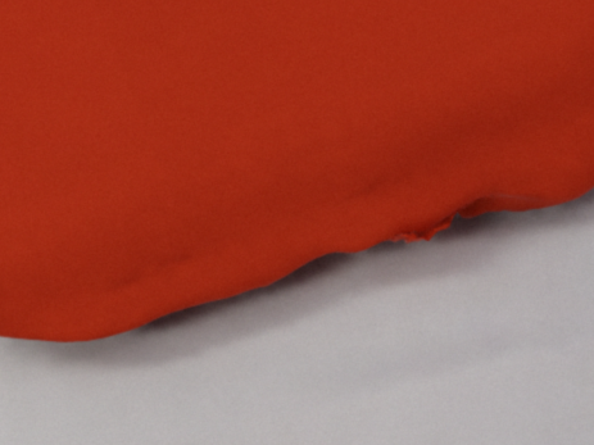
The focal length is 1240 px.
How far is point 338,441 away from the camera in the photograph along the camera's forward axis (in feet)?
1.088

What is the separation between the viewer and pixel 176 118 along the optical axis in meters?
0.314

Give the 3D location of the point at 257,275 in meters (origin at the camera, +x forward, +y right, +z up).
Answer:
(0.324, -0.010, -0.013)

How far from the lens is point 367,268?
0.356 metres

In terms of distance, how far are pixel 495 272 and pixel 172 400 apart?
9.7cm

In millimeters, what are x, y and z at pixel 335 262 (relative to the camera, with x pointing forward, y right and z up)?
(357, 11, -11)

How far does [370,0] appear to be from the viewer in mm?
331

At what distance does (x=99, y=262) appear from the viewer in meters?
0.310

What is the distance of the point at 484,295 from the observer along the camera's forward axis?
351mm

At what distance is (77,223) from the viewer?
30.6 centimetres

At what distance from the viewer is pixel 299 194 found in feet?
1.042

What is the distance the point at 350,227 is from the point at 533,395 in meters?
0.068

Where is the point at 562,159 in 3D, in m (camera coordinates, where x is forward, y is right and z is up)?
(0.335, 0.072, 0.017)

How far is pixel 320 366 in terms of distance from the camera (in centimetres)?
34.2

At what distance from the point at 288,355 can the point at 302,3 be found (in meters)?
0.096
